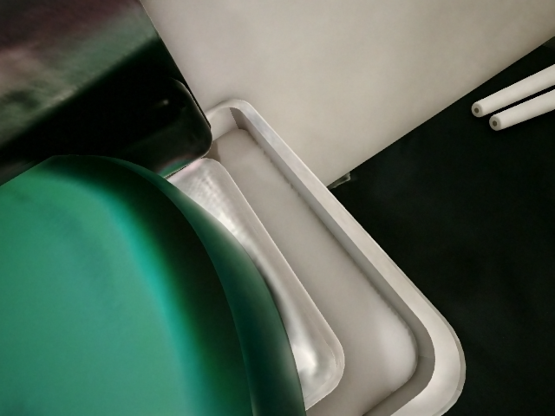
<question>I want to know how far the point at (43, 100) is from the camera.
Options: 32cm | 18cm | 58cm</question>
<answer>18cm</answer>
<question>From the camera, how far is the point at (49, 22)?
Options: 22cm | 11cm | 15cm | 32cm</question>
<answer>15cm</answer>
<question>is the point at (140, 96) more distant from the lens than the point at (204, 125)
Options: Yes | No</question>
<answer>No</answer>
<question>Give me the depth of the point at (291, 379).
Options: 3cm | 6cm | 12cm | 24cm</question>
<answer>12cm</answer>
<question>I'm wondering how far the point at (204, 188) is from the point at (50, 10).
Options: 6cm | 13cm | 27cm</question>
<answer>13cm</answer>
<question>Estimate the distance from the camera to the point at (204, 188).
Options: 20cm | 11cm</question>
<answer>20cm</answer>
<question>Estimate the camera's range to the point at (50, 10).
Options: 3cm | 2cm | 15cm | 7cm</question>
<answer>15cm</answer>
